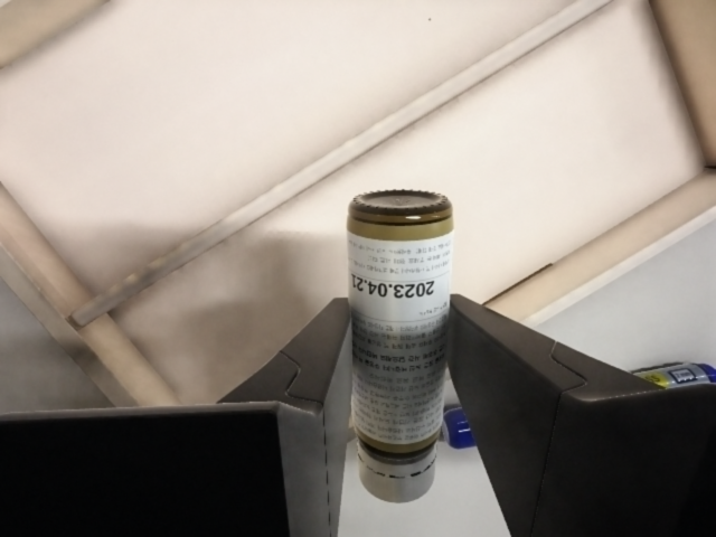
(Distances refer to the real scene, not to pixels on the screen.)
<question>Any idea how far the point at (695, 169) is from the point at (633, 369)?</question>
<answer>Around 0.095 meters, point to point.</answer>
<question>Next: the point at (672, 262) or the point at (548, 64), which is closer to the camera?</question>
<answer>Pretty sure it's the point at (548, 64).</answer>
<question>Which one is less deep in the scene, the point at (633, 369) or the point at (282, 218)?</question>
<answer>The point at (282, 218) is nearer the lens.</answer>
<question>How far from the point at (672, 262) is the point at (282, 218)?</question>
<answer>The distance is about 0.177 meters.</answer>
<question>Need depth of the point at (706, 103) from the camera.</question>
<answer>0.176 meters from the camera.</answer>
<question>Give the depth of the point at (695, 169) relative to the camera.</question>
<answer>That's 0.191 meters.</answer>
